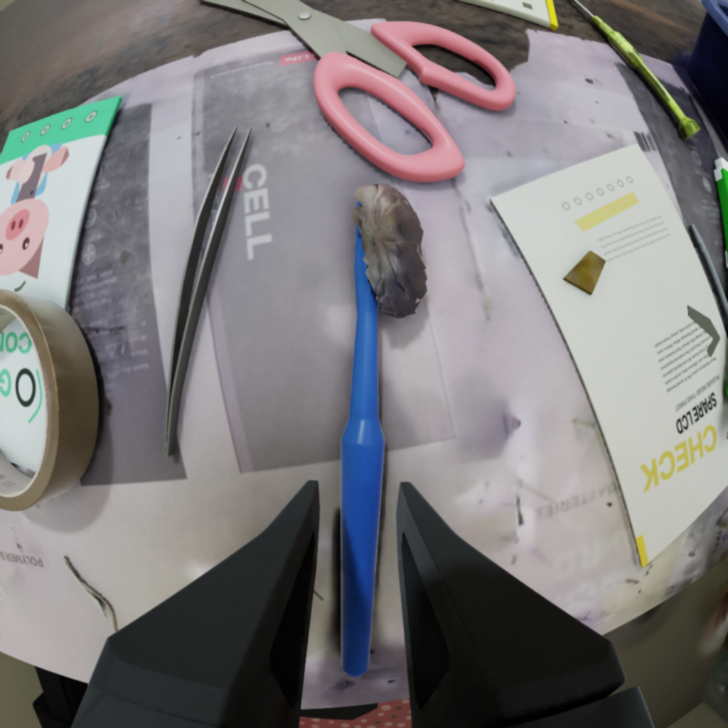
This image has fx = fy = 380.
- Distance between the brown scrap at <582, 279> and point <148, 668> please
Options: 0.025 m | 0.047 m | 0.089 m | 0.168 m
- 0.168 m
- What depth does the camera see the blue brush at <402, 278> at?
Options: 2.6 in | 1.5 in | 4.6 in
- 4.6 in
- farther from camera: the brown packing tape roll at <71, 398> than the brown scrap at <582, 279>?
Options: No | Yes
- No
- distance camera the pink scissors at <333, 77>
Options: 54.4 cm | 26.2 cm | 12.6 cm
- 12.6 cm
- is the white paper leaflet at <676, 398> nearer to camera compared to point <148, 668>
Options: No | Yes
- No
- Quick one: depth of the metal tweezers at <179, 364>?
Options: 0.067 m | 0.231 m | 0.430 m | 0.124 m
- 0.124 m
